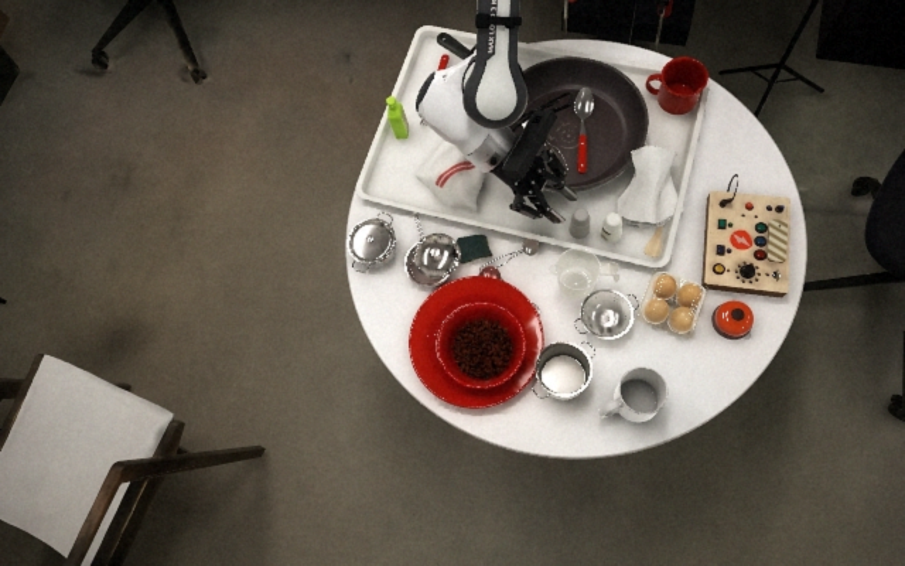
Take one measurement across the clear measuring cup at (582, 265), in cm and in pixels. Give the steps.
Actual size ≈ 8.4 cm
Endpoints: (574, 247), (593, 288)
Size in pixels = √((593 - 574)² + (288 - 247)²) = 45 px
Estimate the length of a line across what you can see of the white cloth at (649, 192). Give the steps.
Actual size ≈ 15.7 cm
Endpoints: (640, 227), (661, 148)
Size in pixels = √((661 - 640)² + (227 - 148)²) = 82 px
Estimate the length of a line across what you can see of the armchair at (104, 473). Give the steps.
Actual size ≈ 40.8 cm
Endpoints: (65, 557), (140, 397)
Size in pixels = √((140 - 65)² + (557 - 397)²) = 177 px
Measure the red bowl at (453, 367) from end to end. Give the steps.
Actual size ≈ 16.3 cm
Endpoints: (437, 345), (525, 345)
Size in pixels = 525 - 437 = 88 px
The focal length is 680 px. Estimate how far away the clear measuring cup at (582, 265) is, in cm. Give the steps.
Distance = focal length · actual size / size in pixels = 680 · 8.4 / 45 = 126.9 cm
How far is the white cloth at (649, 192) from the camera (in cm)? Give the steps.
Distance = focal length · actual size / size in pixels = 680 · 15.7 / 82 = 130.2 cm
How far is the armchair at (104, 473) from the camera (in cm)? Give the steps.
Distance = focal length · actual size / size in pixels = 680 · 40.8 / 177 = 156.7 cm
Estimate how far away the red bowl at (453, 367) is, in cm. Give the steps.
Distance = focal length · actual size / size in pixels = 680 · 16.3 / 88 = 126.0 cm
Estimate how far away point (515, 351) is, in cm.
126.2
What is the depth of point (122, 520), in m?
1.511
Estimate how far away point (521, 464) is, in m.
1.919
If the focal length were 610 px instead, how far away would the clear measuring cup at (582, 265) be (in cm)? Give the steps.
Distance = focal length · actual size / size in pixels = 610 · 8.4 / 45 = 113.9 cm
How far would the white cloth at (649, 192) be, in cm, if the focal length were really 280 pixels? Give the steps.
Distance = focal length · actual size / size in pixels = 280 · 15.7 / 82 = 53.6 cm
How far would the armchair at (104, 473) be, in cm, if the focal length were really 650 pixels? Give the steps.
Distance = focal length · actual size / size in pixels = 650 · 40.8 / 177 = 149.8 cm
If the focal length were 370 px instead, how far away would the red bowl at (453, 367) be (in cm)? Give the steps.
Distance = focal length · actual size / size in pixels = 370 · 16.3 / 88 = 68.5 cm
